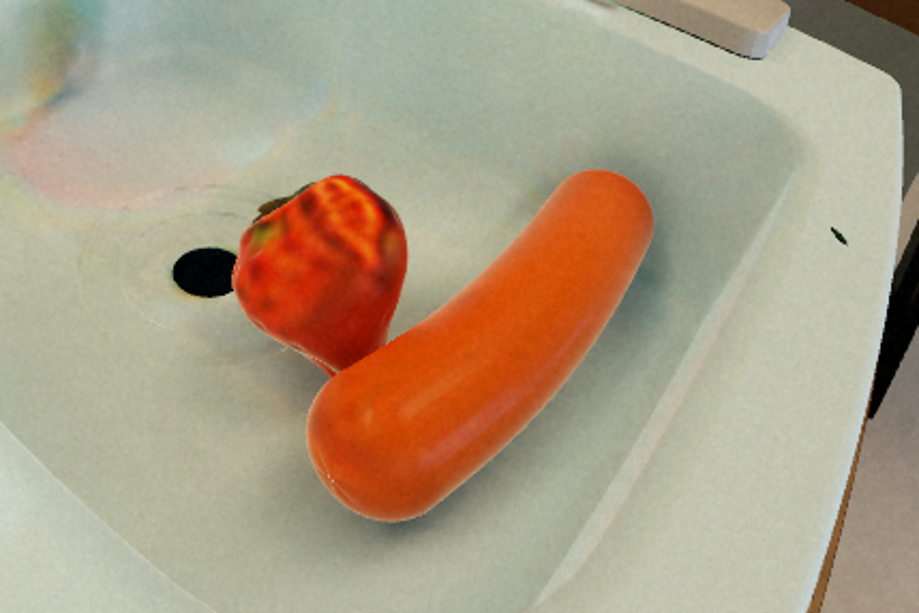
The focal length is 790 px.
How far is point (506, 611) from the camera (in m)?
0.123
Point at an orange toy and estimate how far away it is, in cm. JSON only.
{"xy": [356, 434], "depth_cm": 11.6}
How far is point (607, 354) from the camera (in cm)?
18.1
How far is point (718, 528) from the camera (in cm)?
7.6
